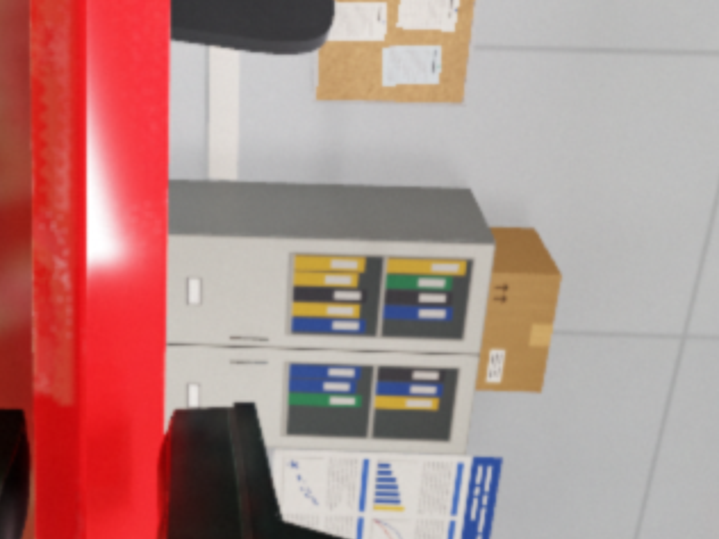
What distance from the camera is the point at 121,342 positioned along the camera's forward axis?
0.164m

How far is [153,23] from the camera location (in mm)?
155

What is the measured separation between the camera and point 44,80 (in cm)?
13.1

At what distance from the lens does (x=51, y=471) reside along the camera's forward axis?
0.146 m

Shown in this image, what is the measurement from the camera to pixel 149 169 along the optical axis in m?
0.162

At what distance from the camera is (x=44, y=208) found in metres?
0.136

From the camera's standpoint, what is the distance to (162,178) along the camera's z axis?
0.543 feet

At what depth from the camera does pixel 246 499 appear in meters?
0.141
